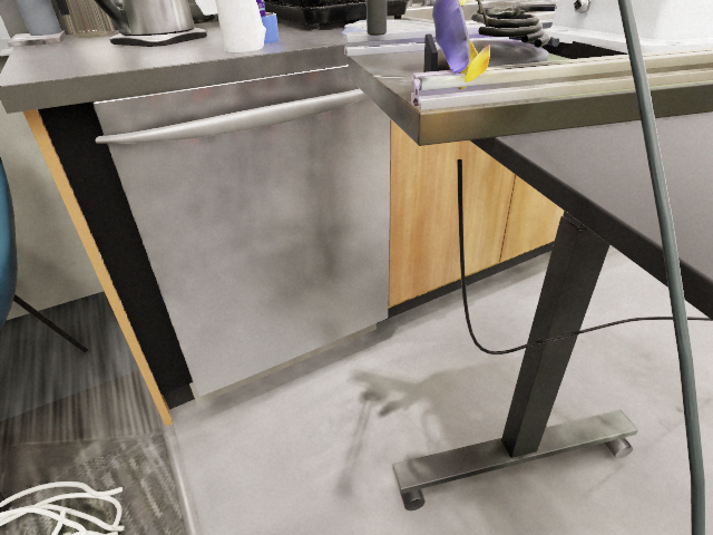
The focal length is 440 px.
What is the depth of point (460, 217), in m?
0.531
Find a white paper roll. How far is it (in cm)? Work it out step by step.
Pixel: (247, 23)
Endpoints: (220, 28), (261, 20)
Size in the image = √((261 - 220)² + (28 - 20)²) = 42 px
Physical size ≈ 7.9 cm
Distance = focal length · physical size / size in the image = 440 · 7.9 / 42 = 82.8 cm
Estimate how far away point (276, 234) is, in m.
0.996
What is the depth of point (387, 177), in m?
1.077
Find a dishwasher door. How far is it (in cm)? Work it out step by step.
Pixel: (305, 217)
Endpoints: (146, 249), (389, 151)
Size in the image = √((389 - 146)² + (249 - 151)²) = 262 px
Physical size ≈ 56.9 cm
Distance = focal length · physical size / size in the image = 440 · 56.9 / 262 = 95.6 cm
